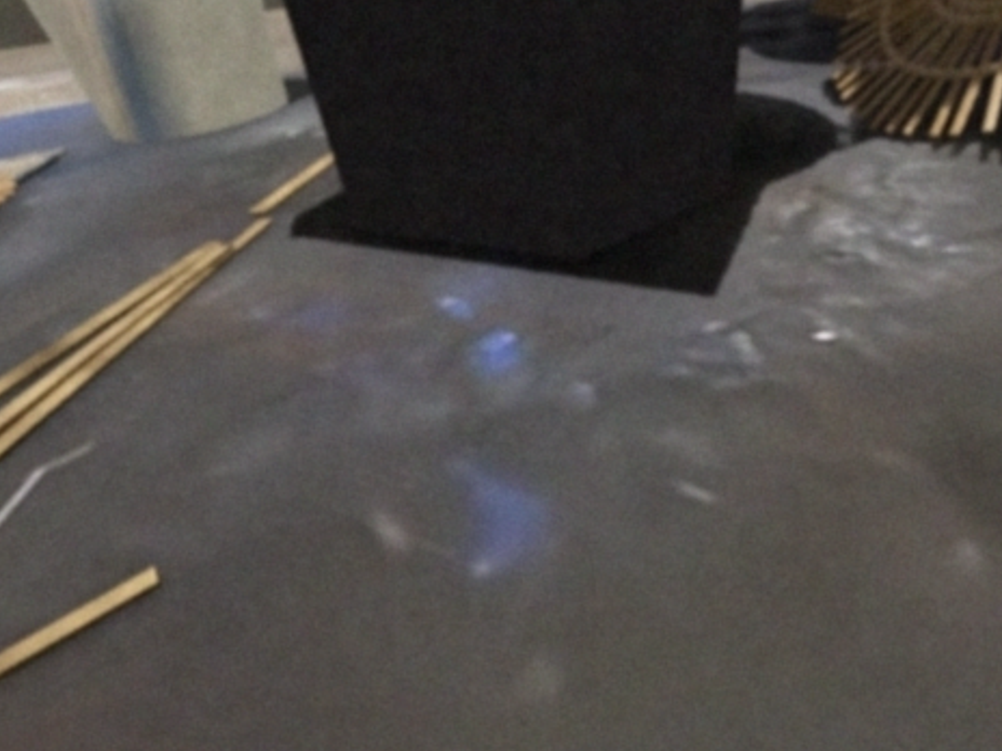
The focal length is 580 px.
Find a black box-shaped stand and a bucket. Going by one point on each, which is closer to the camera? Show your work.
Black box-shaped stand: pixel (504, 89), depth ≈ 25.8 cm
Bucket: pixel (156, 67), depth ≈ 56.8 cm
Depths: 25.8 < 56.8
Closer to the camera: black box-shaped stand
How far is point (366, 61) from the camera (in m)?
0.28
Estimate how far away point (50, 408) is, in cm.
23.3
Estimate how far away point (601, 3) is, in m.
0.24
